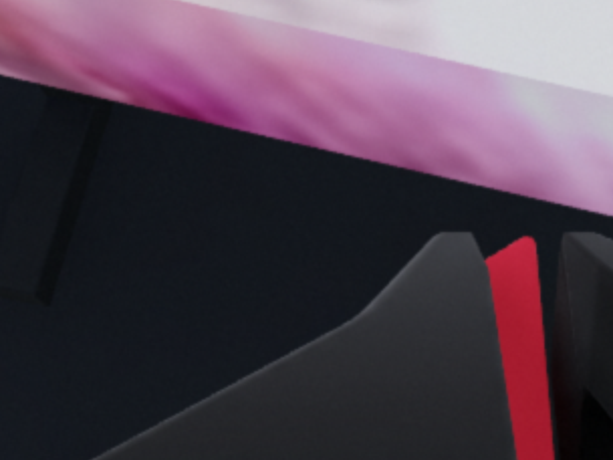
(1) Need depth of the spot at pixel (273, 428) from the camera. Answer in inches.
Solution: 1.5in
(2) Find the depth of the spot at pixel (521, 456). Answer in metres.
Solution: 0.090m
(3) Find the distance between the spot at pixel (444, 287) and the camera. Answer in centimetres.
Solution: 6.5cm
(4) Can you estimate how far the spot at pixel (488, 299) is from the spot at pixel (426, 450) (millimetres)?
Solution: 26mm
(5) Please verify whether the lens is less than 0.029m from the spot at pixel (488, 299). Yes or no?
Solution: no
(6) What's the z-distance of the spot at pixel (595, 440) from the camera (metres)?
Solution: 0.081m
